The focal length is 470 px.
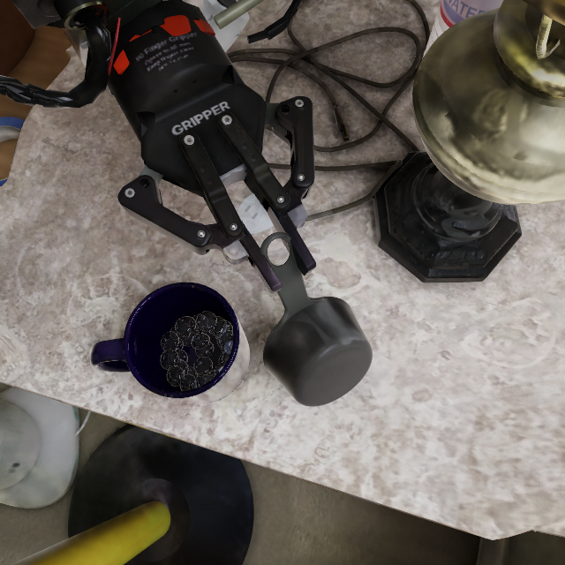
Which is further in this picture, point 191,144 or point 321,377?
point 321,377

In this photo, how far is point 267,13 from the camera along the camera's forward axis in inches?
21.15

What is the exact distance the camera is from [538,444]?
39.4 cm

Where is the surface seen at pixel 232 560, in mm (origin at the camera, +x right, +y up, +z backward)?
(-89, -494, -840)

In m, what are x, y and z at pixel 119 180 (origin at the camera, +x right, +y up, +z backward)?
(-0.166, 0.104, -0.482)

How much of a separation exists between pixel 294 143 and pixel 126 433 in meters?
0.80

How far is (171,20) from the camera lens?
26.8 centimetres

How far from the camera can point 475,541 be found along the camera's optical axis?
86.4cm

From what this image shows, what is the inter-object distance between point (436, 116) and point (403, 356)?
21.8 centimetres

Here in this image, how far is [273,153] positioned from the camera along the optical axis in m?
0.48

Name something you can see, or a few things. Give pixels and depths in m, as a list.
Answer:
- dark cable [342, 124]: 0.477 m
- black measuring cup [314, 350]: 0.323 m
- dark blue mug [146, 345]: 0.373 m

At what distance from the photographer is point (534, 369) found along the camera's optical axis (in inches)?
16.22

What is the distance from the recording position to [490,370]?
0.41 meters

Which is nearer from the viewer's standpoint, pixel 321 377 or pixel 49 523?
pixel 321 377

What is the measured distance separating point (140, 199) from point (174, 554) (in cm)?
76.1

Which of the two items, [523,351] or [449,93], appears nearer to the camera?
[449,93]

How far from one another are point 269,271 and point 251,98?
0.11 m

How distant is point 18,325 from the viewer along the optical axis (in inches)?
17.36
